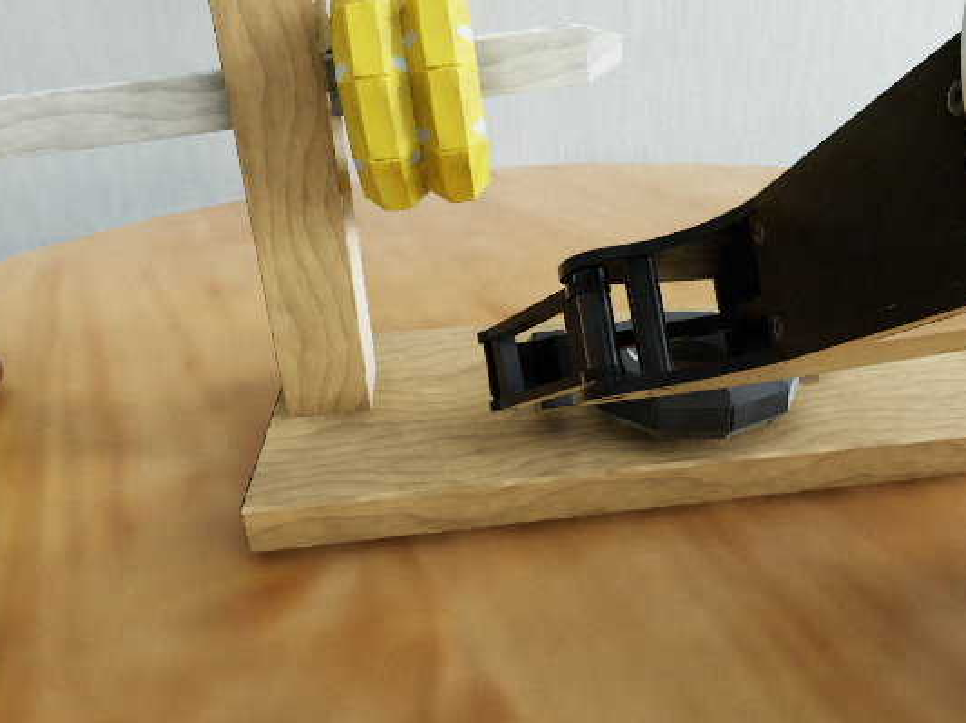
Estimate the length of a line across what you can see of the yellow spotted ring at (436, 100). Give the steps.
Real size ≈ 1.4 cm
Edge pixels: (413, 104), (479, 94)
Size in the image = √((479 - 413)² + (104 - 94)²) = 67 px
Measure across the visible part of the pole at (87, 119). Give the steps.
Real size ≈ 1.4 cm
Edge pixels: (83, 85), (91, 148)
Size in the image = √((91 - 83)² + (148 - 85)²) = 64 px
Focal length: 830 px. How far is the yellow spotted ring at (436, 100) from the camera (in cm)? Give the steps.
Distance from the camera = focal length · real size / size in the image = 830 · 1.4 / 67 = 17.3 cm
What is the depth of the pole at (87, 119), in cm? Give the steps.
Distance from the camera = focal length · real size / size in the image = 830 · 1.4 / 64 = 18.2 cm
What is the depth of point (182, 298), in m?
0.349
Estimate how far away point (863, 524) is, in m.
0.186
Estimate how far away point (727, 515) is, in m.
0.192
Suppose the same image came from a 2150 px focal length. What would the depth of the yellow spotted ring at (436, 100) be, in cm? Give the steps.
Distance from the camera = focal length · real size / size in the image = 2150 · 1.4 / 67 = 44.9 cm
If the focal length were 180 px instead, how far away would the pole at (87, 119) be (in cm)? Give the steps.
Distance from the camera = focal length · real size / size in the image = 180 · 1.4 / 64 = 3.9 cm
